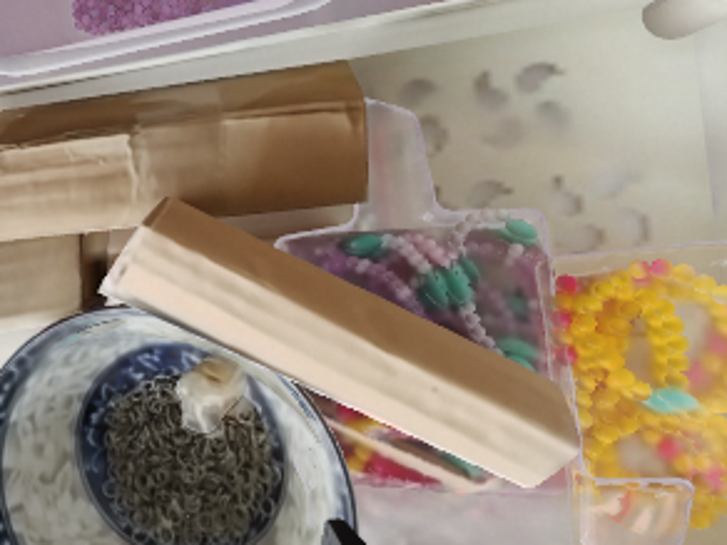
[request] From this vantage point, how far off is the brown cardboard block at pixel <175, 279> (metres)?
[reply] 0.163
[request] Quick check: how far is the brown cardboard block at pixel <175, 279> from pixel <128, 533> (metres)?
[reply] 0.118
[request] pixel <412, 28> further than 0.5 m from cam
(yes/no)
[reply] no
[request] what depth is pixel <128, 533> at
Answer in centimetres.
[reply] 23.1
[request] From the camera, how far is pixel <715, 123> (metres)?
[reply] 0.233
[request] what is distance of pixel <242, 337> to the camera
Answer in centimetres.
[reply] 17.0
